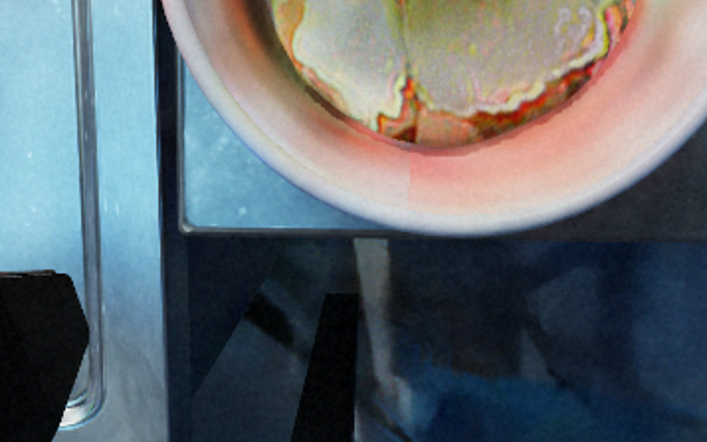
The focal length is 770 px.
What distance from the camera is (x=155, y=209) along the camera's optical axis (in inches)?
16.16

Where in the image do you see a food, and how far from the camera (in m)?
(351, 4), 0.232 m

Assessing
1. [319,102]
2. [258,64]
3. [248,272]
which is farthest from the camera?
[248,272]

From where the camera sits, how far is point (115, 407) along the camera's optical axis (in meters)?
0.426

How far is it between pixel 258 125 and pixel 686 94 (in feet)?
0.391

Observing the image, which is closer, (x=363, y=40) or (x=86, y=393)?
(x=363, y=40)

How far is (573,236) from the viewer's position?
0.299 m

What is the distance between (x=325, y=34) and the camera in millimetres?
237

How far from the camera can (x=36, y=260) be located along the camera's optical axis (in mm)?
424

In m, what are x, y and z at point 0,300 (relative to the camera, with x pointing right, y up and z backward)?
(-0.036, -0.008, -0.080)

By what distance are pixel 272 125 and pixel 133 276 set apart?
0.739 ft

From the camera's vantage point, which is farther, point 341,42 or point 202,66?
point 341,42

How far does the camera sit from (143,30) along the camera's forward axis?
0.398m

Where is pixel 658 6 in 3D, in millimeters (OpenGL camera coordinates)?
(95, 67, -235)

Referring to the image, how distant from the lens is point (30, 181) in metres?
0.418

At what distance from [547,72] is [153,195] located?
23.7 centimetres

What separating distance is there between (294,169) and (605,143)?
90 mm

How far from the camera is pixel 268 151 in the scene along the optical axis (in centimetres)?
20.7
